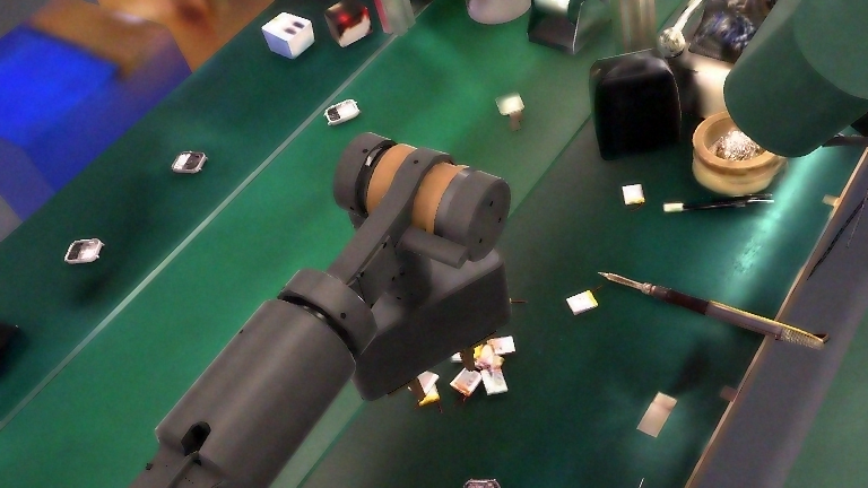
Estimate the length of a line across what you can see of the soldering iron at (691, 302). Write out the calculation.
Physical span ≈ 23.4 cm
Edge pixels: (597, 272), (823, 345)
Span in the image = √((823 - 597)² + (345 - 272)²) = 237 px
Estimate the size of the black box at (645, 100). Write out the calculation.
Physical span ≈ 10.0 cm
Edge pixels: (591, 112), (677, 94)
Span in the image = √((677 - 591)² + (112 - 94)²) = 88 px
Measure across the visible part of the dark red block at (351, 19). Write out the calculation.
Physical span ≈ 6.8 cm
Edge pixels: (330, 31), (367, 11)
Span in the image = √((367 - 330)² + (31 - 11)²) = 42 px
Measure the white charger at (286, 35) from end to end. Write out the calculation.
Physical span ≈ 7.7 cm
Edge pixels: (270, 49), (307, 19)
Span in the image = √((307 - 270)² + (49 - 19)²) = 48 px
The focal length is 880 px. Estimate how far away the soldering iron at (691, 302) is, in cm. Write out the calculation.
Depth = focal length × physical span / span in the image = 880 × 23.4 / 237 = 86.9 cm
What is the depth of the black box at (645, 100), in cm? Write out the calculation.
Depth = focal length × physical span / span in the image = 880 × 10.0 / 88 = 100.0 cm
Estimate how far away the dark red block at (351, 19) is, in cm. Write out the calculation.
Depth = focal length × physical span / span in the image = 880 × 6.8 / 42 = 142.5 cm
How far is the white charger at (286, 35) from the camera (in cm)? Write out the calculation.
Depth = focal length × physical span / span in the image = 880 × 7.7 / 48 = 141.2 cm
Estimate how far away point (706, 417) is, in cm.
82.9
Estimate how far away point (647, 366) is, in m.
0.879
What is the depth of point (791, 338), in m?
0.853
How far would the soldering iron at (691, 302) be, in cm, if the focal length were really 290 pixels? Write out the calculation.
Depth = focal length × physical span / span in the image = 290 × 23.4 / 237 = 28.6 cm
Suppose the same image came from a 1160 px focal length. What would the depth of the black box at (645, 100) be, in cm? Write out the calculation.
Depth = focal length × physical span / span in the image = 1160 × 10.0 / 88 = 131.8 cm
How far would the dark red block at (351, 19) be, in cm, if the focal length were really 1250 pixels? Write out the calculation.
Depth = focal length × physical span / span in the image = 1250 × 6.8 / 42 = 202.4 cm
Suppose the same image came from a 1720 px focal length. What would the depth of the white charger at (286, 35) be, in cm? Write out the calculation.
Depth = focal length × physical span / span in the image = 1720 × 7.7 / 48 = 275.9 cm
